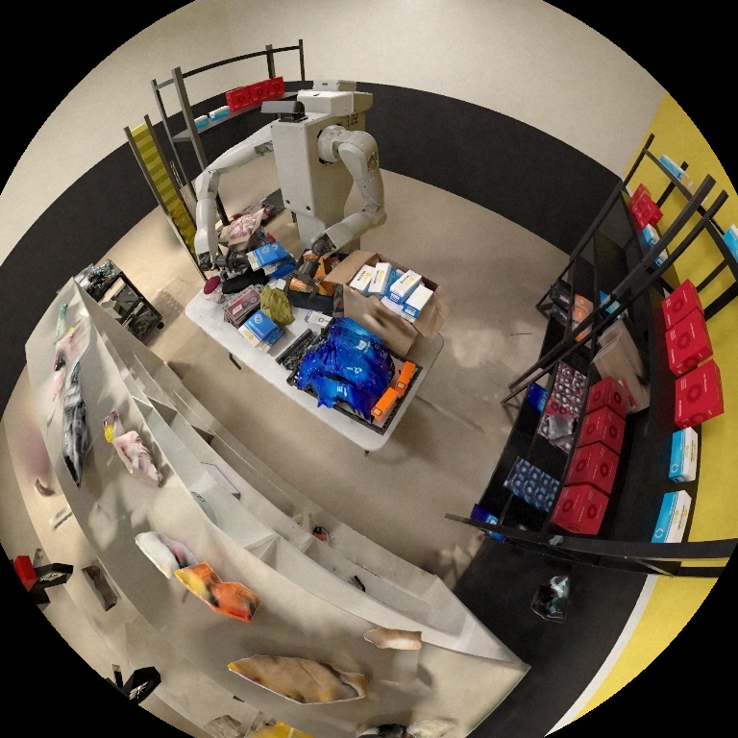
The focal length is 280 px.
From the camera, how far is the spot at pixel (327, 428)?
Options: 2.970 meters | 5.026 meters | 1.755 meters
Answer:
1.755 meters
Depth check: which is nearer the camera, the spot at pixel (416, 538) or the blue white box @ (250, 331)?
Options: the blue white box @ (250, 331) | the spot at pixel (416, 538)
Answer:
the blue white box @ (250, 331)
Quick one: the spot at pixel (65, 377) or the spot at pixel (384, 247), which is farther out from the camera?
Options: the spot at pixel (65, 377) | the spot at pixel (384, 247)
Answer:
the spot at pixel (384, 247)
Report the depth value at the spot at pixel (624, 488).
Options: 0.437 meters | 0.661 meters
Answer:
0.661 meters
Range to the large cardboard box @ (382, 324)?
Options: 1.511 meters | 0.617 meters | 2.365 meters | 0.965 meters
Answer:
0.965 meters
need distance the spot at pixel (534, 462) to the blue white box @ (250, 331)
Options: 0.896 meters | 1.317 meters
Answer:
1.317 meters
